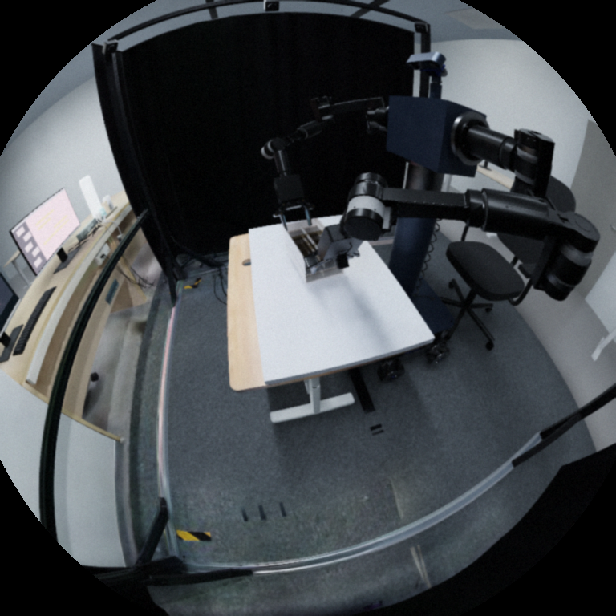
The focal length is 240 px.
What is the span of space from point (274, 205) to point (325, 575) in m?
2.42

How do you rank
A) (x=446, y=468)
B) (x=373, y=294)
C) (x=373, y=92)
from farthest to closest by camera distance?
(x=373, y=92), (x=446, y=468), (x=373, y=294)

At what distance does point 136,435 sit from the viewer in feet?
3.15

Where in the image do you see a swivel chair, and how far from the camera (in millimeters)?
(503,281), 988 millimeters

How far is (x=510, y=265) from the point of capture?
1.08 metres

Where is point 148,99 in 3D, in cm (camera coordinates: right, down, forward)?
(-113.3, -148.1, 92.9)

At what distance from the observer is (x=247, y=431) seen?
1029mm

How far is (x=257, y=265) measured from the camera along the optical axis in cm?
88.5

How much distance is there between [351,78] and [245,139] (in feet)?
3.12

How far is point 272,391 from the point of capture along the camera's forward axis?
1.17 meters

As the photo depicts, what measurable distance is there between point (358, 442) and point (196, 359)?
1.03 metres

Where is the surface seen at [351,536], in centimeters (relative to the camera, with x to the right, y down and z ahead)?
(18.7, 97.9, 66.4)

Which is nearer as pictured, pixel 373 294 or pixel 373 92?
pixel 373 294

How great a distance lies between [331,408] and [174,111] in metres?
2.14

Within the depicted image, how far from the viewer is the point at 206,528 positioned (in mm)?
674

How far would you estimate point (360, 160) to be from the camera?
1.73m

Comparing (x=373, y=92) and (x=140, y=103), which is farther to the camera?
(x=373, y=92)

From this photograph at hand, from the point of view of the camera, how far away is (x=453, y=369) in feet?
3.88
